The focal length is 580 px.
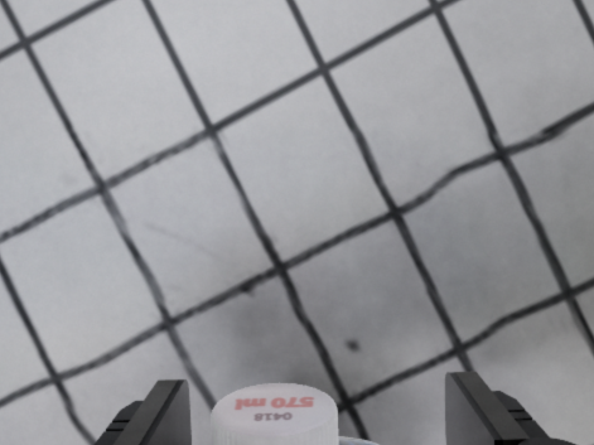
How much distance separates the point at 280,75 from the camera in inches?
6.68

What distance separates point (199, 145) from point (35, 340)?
0.258 feet

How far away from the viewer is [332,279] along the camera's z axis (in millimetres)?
177

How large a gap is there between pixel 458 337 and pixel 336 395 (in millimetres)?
42

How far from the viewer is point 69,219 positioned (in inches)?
6.90

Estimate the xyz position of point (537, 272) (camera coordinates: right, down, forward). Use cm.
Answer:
(7.3, 1.5, 17.5)

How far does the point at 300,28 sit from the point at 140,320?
10.1 cm

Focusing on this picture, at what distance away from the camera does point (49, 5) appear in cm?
16.8

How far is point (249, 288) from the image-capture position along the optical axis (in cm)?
17.7

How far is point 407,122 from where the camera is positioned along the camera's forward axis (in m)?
0.171

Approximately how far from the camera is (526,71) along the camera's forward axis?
16.8 cm

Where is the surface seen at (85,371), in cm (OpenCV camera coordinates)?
(-6.5, 4.6, 18.0)

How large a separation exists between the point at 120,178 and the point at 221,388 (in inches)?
2.82

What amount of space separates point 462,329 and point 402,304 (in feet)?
0.065

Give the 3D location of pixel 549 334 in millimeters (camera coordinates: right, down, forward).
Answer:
(77, 34, 178)

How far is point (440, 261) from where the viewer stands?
0.176m

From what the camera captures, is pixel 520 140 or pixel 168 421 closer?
pixel 168 421

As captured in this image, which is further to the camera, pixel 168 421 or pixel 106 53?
pixel 106 53

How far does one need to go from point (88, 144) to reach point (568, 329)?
156 mm

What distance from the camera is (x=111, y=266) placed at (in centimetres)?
17.7
